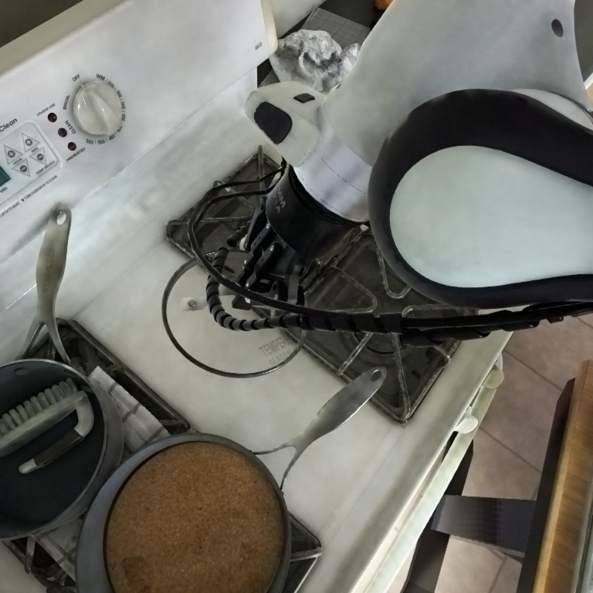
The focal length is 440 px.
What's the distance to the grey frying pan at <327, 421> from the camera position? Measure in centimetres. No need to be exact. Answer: approx. 47 cm
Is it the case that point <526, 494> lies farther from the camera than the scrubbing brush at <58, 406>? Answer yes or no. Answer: yes
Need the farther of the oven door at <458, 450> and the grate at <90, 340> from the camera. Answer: the oven door
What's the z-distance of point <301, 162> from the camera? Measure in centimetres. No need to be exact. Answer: approx. 32 cm
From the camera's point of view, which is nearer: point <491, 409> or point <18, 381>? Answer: point <18, 381>
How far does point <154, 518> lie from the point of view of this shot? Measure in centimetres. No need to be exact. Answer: approx. 46 cm
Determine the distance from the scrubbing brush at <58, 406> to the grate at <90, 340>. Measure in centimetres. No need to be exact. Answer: approx. 12 cm
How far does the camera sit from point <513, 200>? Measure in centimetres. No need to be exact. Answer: approx. 17 cm
